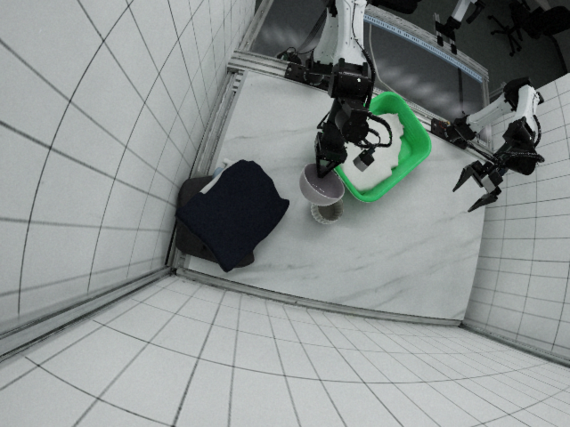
I'd like the distance from the camera to the green container at pixel (413, 141). Give it in centimetres.
Answer:
around 87 cm
Based on this photo, what's the distance between the green container at pixel (413, 141) and the pale purple bowl at pixel (318, 195), in centimetres?
Answer:
around 53 cm
Where along the depth axis is pixel (114, 380), counting from the camera, in centimetres?
Answer:
around 21 cm
Need depth of pixel (212, 277) from the camera. Give it in centimetres.
Answer:
around 80 cm
Guess how far the pale purple bowl at pixel (318, 195) is from the lens. Give it in centimetres.
Answer:
around 59 cm
